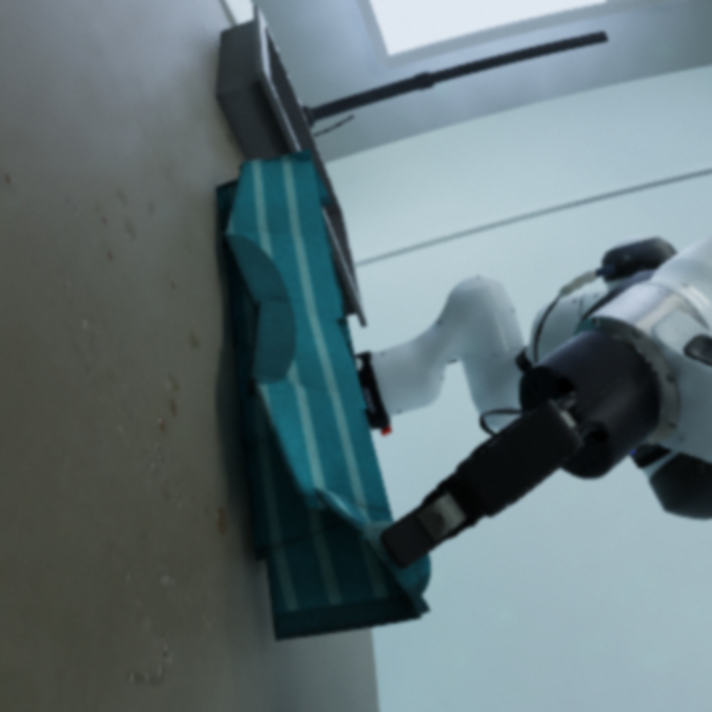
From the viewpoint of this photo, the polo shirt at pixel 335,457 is 40 cm away.
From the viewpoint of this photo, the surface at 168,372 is 36 cm away.
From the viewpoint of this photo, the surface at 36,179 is 27 cm away.
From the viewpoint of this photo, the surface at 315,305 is 49 cm away.
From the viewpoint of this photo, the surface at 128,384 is 31 cm away.
